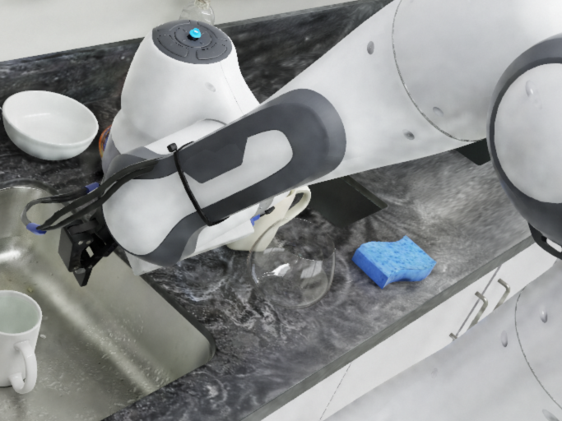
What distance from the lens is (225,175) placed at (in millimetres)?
681

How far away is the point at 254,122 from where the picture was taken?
653 millimetres

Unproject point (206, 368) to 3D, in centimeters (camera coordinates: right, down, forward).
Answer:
(-9.0, 19.1, 113.8)

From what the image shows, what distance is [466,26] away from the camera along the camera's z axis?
563 millimetres

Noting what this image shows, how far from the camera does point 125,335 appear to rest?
4.262ft

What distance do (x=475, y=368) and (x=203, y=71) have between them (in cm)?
34.5

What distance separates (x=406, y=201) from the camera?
1.62 meters

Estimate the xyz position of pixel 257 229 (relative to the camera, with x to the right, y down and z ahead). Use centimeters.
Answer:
(-3.3, 2.6, 131.8)

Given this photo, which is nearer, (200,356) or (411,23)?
(411,23)

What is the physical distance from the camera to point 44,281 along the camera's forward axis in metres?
1.36

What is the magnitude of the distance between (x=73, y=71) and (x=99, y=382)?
1.631ft

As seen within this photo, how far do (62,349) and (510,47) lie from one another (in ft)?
2.92

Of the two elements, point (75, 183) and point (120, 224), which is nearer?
point (120, 224)

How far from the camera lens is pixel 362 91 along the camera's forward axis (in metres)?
0.62

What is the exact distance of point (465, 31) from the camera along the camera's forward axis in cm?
56.4

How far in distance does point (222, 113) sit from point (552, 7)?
1.080ft

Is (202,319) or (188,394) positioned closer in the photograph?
(188,394)
